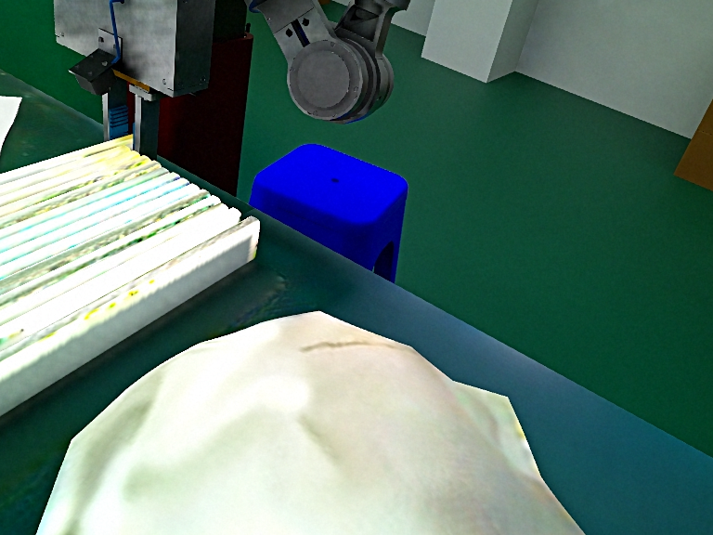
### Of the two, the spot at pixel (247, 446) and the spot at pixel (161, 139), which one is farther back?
The spot at pixel (161, 139), I'd say.

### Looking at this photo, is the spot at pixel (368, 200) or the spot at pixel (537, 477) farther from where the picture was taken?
The more distant is the spot at pixel (368, 200).

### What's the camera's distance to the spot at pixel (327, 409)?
Estimated at 0.411 m.

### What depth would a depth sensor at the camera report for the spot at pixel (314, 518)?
The camera is 0.345 m from the spot at pixel (314, 518).

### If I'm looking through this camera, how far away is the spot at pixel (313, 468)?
Its depth is about 0.375 m.

